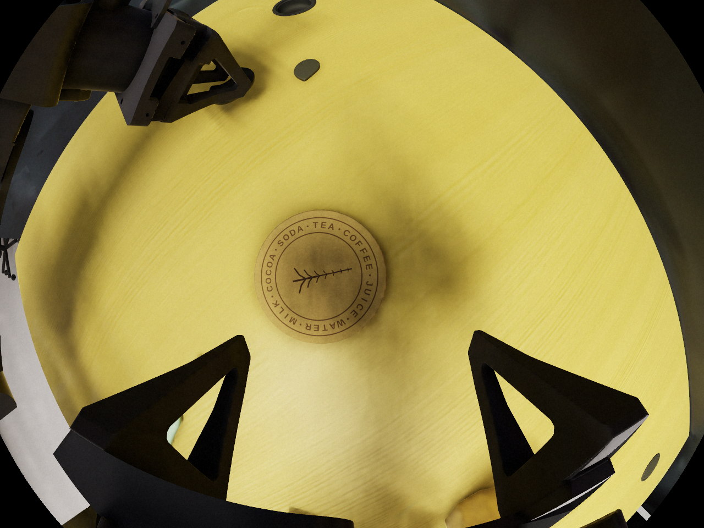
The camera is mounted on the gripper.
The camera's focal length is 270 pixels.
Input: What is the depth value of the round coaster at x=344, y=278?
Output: 0.188 meters
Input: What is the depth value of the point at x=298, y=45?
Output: 0.216 meters
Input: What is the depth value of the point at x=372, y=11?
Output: 0.218 meters
